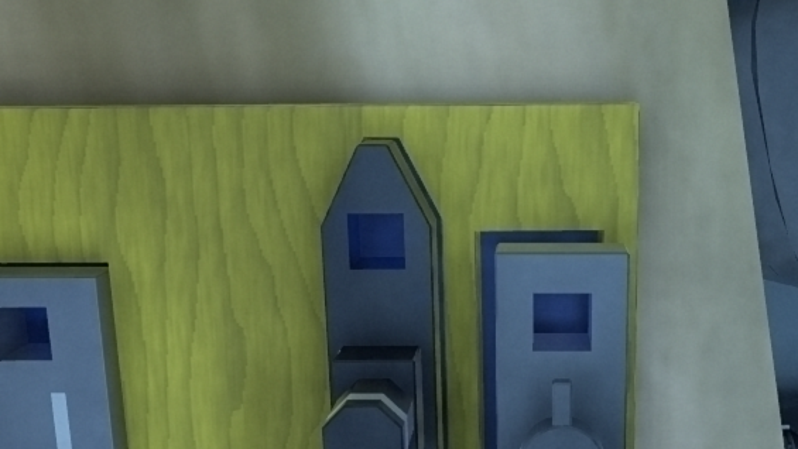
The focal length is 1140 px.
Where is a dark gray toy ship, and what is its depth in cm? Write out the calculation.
Position in the image: (383, 445)
Edges: (329, 382), (440, 379)
Size in pixels = sqrt((440 - 329)^2 + (382 - 379)^2) = 111 px
True size: about 1.5 cm
Distance from the camera = focal length * true size / size in pixels = 1140 * 1.5 / 111 = 15.4 cm
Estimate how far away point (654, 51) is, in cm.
16.1
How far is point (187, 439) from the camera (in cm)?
16.7
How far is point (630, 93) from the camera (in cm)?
16.3
